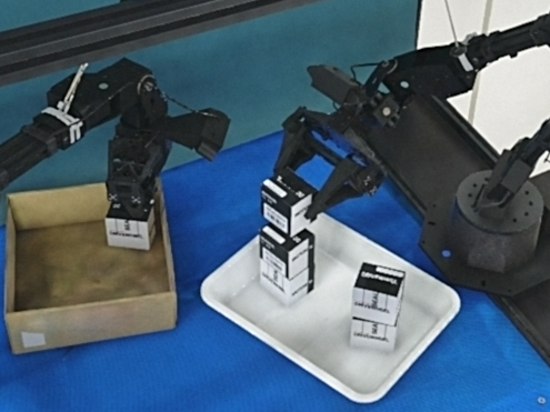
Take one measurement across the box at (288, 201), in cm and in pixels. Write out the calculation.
Real span ≈ 8.5 cm
Edges: (263, 182), (314, 220)
Span in the image = √((314 - 263)² + (220 - 182)²) = 64 px
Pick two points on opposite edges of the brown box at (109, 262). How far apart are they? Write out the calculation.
Real span ≈ 21.4 cm
Edges: (4, 274), (171, 255)
Span in the image = √((171 - 4)² + (274 - 255)²) = 168 px
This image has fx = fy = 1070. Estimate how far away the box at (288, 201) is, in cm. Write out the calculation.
Distance from the camera = focal length × real span / span in the image = 1070 × 8.5 / 64 = 142.1 cm
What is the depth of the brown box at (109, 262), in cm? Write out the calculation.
Distance from the camera = focal length × real span / span in the image = 1070 × 21.4 / 168 = 136.3 cm
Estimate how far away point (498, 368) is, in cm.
141.0
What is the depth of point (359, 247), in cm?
151.0
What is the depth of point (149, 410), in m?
1.31
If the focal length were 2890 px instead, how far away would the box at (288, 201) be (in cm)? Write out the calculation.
Distance from the camera = focal length × real span / span in the image = 2890 × 8.5 / 64 = 383.8 cm
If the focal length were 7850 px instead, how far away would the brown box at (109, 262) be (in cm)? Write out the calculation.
Distance from the camera = focal length × real span / span in the image = 7850 × 21.4 / 168 = 999.9 cm
